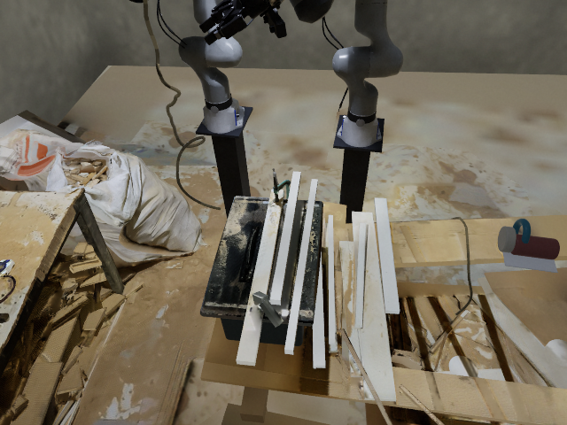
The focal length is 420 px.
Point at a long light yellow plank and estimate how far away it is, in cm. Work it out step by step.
Pixel: (435, 238)
Opposite edges: (391, 244), (465, 241)
Apparent size = √((465 − 391)² + (244 − 241)²) = 74 px
Physical size ≈ 29.4 cm
Distance from the camera = focal length × physical size / apparent size = 420 × 29.4 / 74 = 166.9 cm
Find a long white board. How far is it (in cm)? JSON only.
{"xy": [253, 331], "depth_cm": 114.2}
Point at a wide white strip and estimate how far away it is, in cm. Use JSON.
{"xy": [381, 204], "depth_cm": 179.6}
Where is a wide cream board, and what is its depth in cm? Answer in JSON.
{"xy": [378, 347], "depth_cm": 134.8}
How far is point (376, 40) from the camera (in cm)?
144.8
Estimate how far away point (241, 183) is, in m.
2.10
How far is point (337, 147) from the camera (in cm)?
173.7
